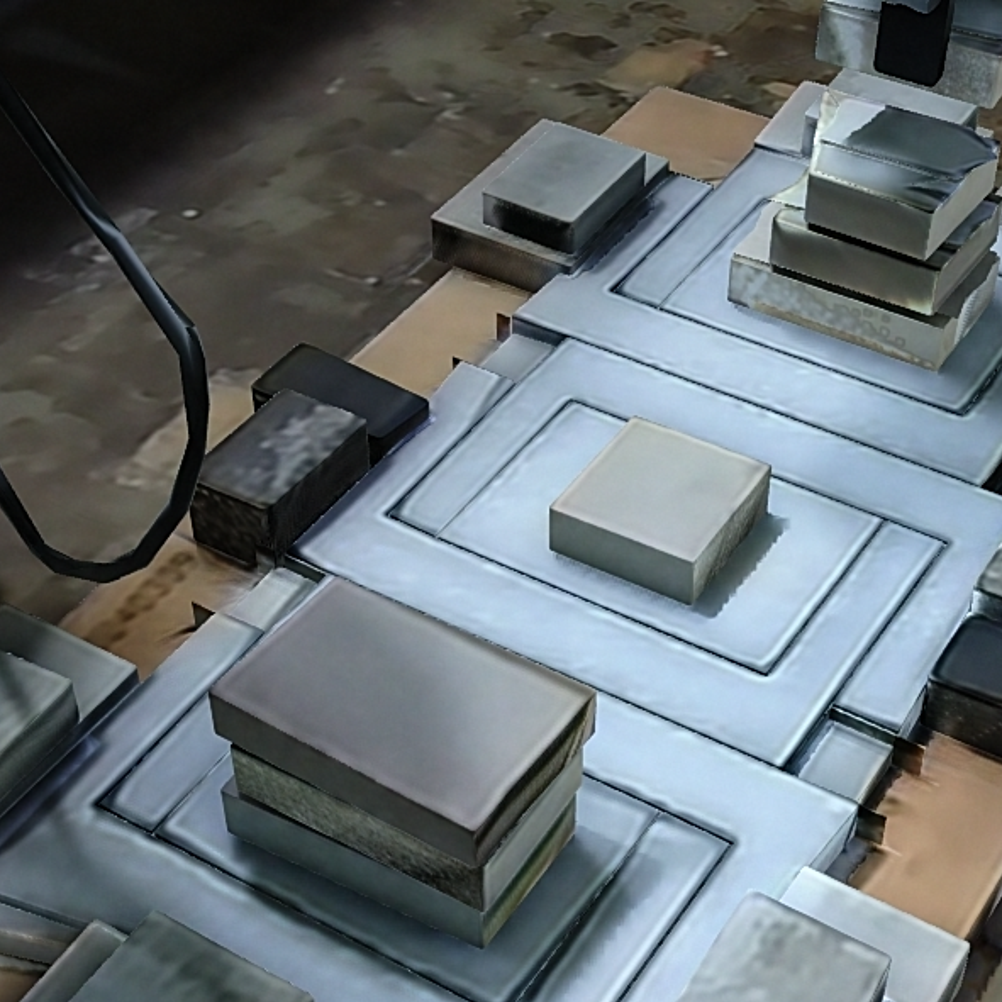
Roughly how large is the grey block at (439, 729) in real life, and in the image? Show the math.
True span ≈ 8.4 cm
Edges: (264, 639), (549, 786)
Span in the image = √((549 − 264)² + (786 − 639)²) = 321 px
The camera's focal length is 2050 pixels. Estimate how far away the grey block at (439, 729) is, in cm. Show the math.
Distance = focal length × true span ÷ span in the image = 2050 × 8.4 ÷ 321 = 53.6 cm
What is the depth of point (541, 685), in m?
0.52
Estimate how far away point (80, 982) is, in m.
0.52
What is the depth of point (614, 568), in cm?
62.2
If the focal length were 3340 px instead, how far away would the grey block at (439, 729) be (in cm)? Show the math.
Distance = focal length × true span ÷ span in the image = 3340 × 8.4 ÷ 321 = 87.4 cm
